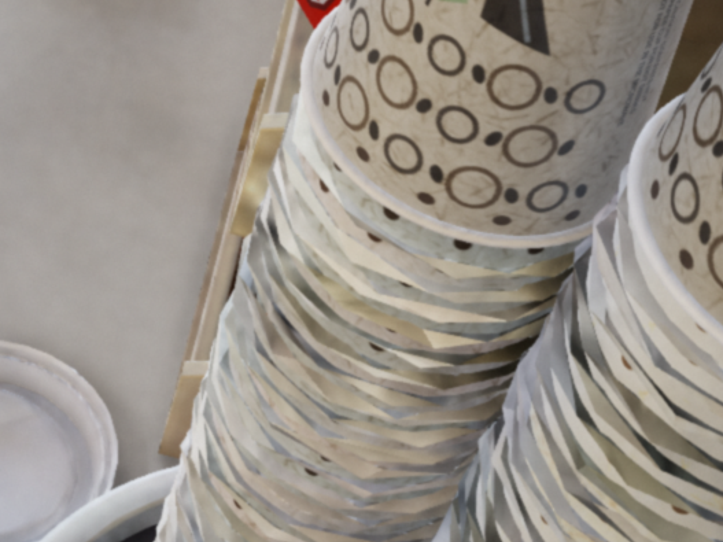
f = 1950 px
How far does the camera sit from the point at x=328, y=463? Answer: approximately 0.530 metres
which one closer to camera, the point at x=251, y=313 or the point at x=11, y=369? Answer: the point at x=251, y=313
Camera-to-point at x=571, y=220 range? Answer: approximately 0.459 metres
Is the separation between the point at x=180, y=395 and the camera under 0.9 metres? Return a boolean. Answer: true
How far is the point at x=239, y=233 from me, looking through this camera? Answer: approximately 0.635 metres
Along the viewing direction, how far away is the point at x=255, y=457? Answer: approximately 0.540 metres
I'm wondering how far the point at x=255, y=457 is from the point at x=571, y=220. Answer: approximately 0.130 metres
